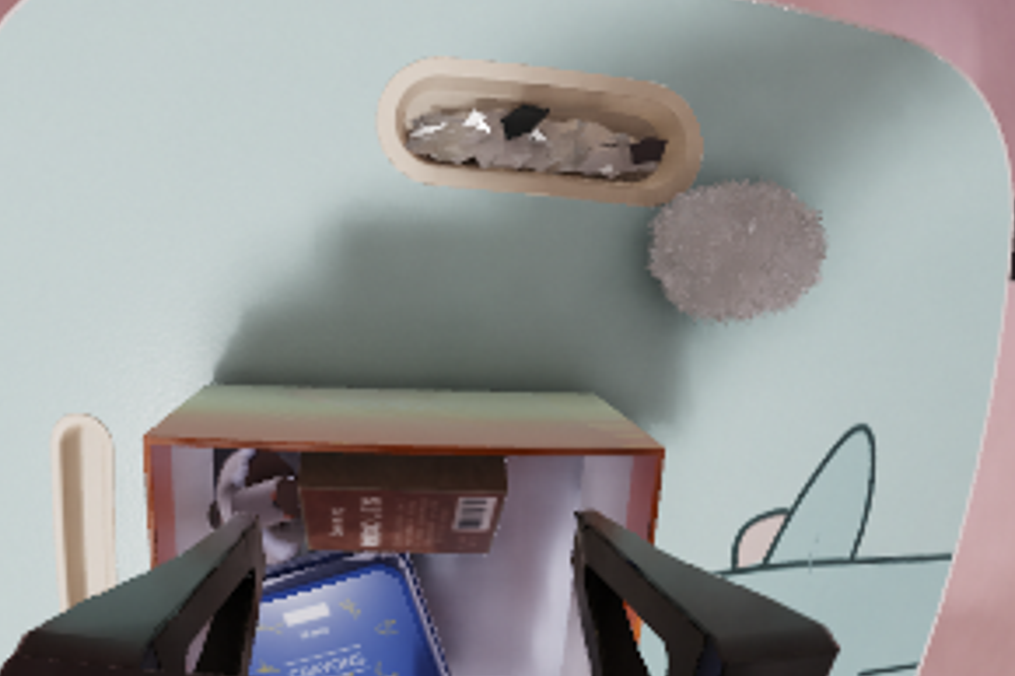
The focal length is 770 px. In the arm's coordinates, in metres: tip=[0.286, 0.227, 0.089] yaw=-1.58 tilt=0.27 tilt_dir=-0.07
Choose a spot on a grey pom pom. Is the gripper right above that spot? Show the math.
Grey pom pom: at (729, 239)
Spot straight below the gripper: (413, 484)
Gap right in the picture: about 0.088 m
Gap up in the picture: about 0.066 m
Picture right, in the arm's axes = (cos(yaw), sin(yaw)) = (cos(-1.58), sin(-1.58)) = (-0.009, -1.000)
Picture up, in the arm's axes = (-sin(yaw), cos(yaw)) = (1.000, -0.009)
Move = gap right * picture right + gap up * picture up = 0.088 * (-0.009, -1.000) + 0.066 * (1.000, -0.009) = (0.065, -0.089) m
Target = tip + move = (0.286, 0.227) + (0.065, -0.089) = (0.351, 0.138) m
Distance to move = sqrt(0.065^2 + (-0.089)^2) = 0.110 m
Lined up (within 0.02 m)? 0.110 >= 0.02, so no
